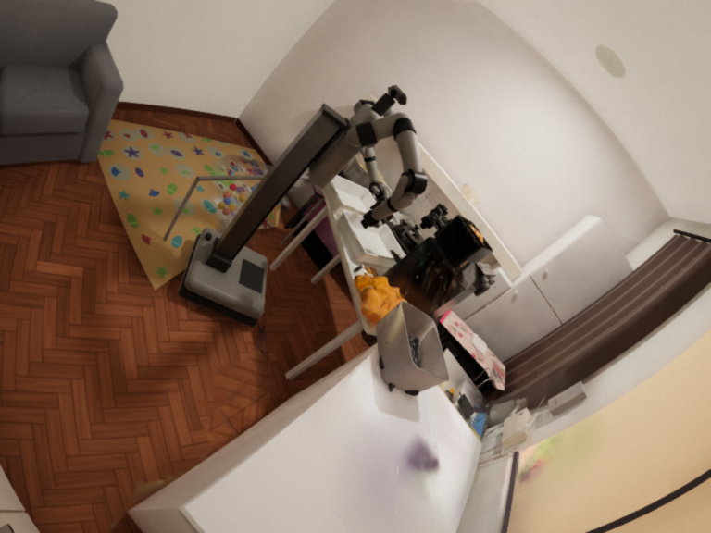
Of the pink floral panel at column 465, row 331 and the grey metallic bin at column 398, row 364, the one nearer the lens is the grey metallic bin.
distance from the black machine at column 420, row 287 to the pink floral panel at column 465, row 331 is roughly sixty-three centimetres
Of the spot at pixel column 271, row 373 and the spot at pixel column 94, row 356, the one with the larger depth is the spot at pixel column 271, row 373.
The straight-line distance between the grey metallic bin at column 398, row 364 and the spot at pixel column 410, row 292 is fifty-eight centimetres.
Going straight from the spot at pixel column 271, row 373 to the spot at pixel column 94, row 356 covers ninety-eight centimetres.
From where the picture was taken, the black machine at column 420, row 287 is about one hundred sixty centimetres away.
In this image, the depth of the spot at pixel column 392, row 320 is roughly one hundred twenty-four centimetres.
